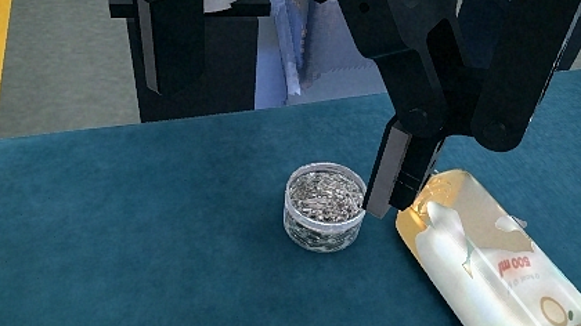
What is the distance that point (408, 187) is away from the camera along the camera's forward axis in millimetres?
145

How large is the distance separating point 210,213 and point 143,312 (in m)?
0.09

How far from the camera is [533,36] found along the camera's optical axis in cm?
9.6

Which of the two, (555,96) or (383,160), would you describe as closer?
(383,160)

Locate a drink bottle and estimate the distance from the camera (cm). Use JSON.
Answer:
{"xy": [513, 293], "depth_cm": 28.8}

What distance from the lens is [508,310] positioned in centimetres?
28.6

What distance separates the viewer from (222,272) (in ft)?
1.16

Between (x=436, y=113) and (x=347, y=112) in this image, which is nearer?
(x=436, y=113)

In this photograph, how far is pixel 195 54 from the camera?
0.19 meters

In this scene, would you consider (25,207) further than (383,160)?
Yes

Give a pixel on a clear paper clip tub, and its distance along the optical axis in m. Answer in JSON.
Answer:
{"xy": [331, 239], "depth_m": 0.358}

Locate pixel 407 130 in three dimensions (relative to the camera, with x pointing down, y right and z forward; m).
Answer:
(-0.008, 0.030, 0.127)

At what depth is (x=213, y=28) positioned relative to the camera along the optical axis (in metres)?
0.59

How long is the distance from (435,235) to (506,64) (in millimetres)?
242

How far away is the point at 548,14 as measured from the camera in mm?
92

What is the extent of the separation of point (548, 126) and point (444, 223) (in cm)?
25.2

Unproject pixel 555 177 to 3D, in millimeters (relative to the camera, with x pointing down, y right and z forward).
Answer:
(14, 242, 447)

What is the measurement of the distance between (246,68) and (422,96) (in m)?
0.53

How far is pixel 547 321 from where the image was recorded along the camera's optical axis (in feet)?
0.90
